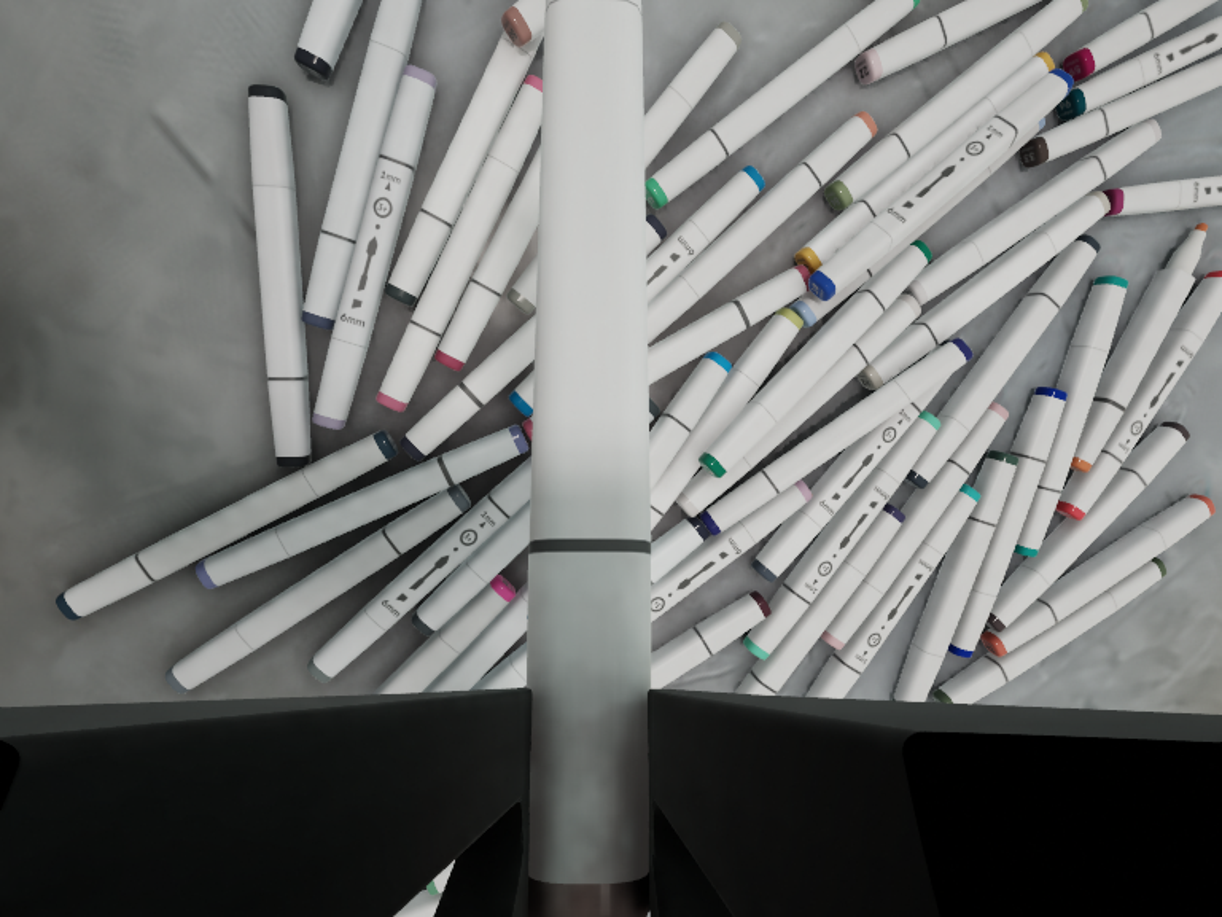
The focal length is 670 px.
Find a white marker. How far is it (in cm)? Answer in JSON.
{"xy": [861, 515], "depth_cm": 34.1}
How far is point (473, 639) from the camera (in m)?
0.32
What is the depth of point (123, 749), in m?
0.01
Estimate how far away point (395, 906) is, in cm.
3.2
